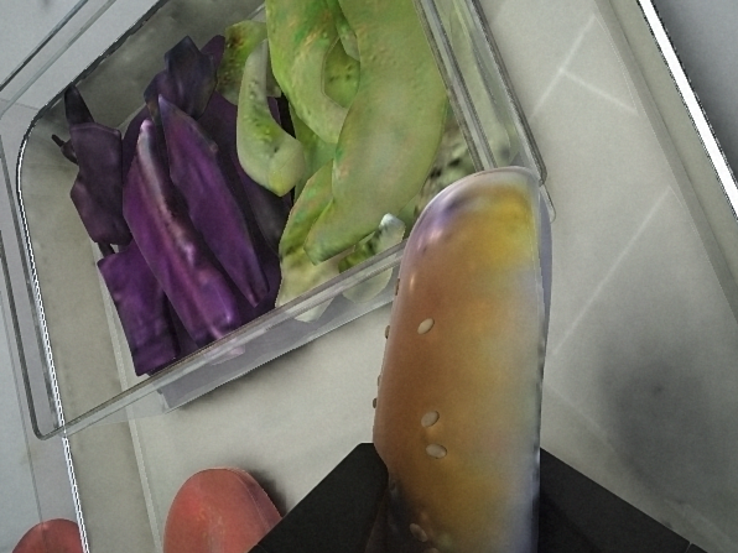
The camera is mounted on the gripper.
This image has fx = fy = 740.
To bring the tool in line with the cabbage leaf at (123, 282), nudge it left.
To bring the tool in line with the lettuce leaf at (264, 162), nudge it left.
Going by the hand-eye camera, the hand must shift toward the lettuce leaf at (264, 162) up.
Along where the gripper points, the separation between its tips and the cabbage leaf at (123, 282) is 17.3 centimeters.
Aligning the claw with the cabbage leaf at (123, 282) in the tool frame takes 10.6 centimeters to the left and 2.0 centimeters down.
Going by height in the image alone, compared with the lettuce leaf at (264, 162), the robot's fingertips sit lower.
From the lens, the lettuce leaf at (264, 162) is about 23.9 centimeters away.
